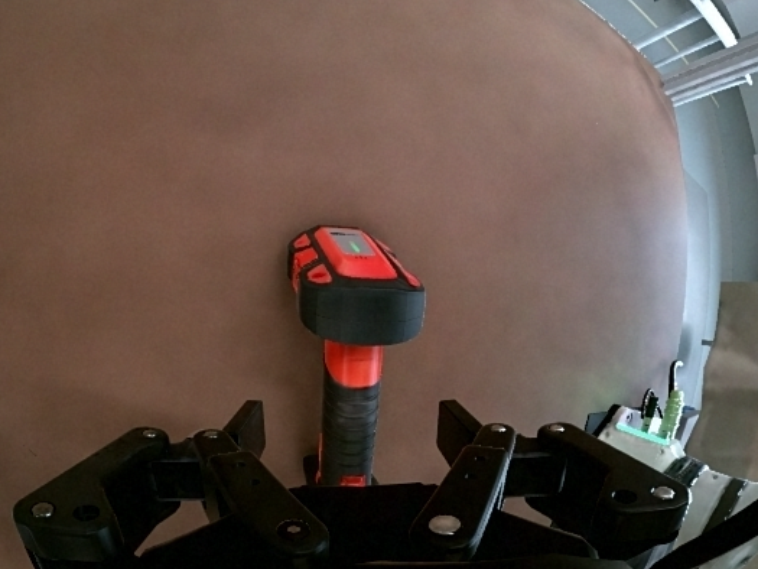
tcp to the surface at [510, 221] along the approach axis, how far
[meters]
0.149 m.

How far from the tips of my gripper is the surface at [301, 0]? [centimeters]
33.1 cm.

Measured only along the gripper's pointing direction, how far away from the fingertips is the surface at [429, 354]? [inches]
5.2 in.

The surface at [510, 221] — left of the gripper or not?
No.

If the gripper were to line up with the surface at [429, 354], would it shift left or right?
Right.

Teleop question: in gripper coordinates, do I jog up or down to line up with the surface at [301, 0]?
Up.

